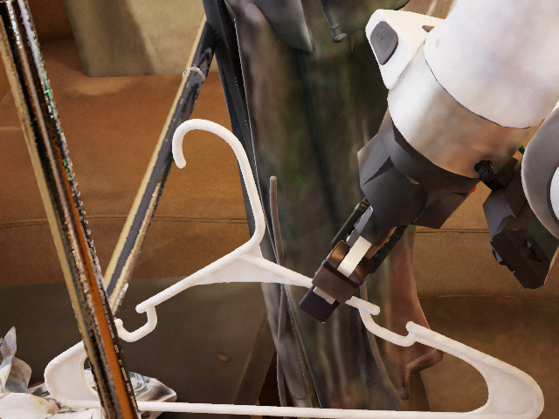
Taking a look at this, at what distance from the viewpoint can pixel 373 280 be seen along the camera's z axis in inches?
62.15

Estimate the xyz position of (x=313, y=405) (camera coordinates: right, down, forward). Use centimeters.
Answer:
(3.3, 19.2, 167.9)

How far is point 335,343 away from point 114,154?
776 millimetres

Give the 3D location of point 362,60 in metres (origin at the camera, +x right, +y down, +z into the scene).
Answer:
(0.071, -0.127, 1.471)

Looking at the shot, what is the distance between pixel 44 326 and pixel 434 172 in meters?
0.982

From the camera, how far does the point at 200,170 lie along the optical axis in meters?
2.192

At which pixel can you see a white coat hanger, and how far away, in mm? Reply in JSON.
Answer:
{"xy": [500, 377], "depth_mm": 1163}

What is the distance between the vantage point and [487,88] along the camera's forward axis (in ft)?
3.333

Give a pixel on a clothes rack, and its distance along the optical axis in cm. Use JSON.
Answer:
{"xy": [106, 356], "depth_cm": 111.4}

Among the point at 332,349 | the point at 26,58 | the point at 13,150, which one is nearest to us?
the point at 26,58

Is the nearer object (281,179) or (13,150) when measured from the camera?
(281,179)

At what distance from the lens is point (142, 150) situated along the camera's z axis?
7.513 ft

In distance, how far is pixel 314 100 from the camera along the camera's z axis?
1456mm

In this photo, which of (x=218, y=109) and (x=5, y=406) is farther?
(x=218, y=109)

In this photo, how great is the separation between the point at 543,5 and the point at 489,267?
107.5 centimetres

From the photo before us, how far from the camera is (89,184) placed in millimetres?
2219

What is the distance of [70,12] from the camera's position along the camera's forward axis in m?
2.581

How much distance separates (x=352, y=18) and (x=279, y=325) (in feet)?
1.263

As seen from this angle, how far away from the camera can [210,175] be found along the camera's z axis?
2177mm
